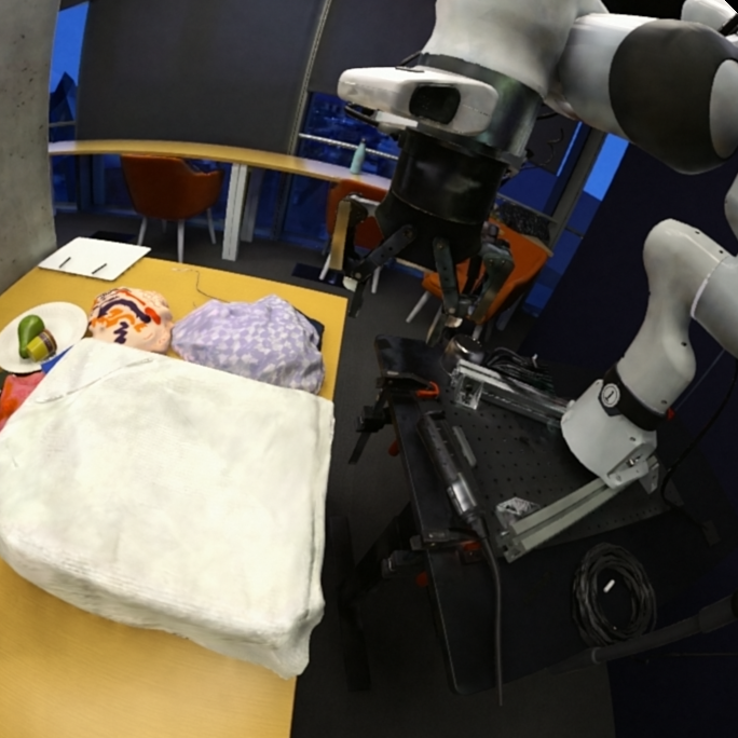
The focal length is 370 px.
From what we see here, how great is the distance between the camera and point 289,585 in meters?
0.266

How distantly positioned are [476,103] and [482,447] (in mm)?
473

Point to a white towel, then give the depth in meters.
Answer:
[100,452], 0.289 meters

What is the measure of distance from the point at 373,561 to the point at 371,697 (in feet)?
1.780

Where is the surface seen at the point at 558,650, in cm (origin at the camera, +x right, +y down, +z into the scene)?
(24.2, 34.3, 32.2)

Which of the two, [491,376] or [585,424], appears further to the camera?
[491,376]

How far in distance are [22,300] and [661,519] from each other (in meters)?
1.513

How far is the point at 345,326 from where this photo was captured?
7.146 feet

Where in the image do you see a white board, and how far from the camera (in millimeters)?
[122, 256], 834 millimeters

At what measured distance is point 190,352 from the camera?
58.3 cm

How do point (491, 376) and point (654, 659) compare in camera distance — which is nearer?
point (491, 376)

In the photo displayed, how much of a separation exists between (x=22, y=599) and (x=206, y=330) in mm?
525

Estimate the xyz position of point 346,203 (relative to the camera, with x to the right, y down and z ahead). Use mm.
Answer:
(-15, -123, 256)

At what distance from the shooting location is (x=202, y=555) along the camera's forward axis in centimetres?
26.7

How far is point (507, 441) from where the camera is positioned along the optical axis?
0.561 m

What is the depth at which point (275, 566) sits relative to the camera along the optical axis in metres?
0.276

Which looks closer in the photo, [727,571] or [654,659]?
[727,571]

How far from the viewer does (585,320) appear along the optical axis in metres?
1.781

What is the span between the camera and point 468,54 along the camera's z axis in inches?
5.97
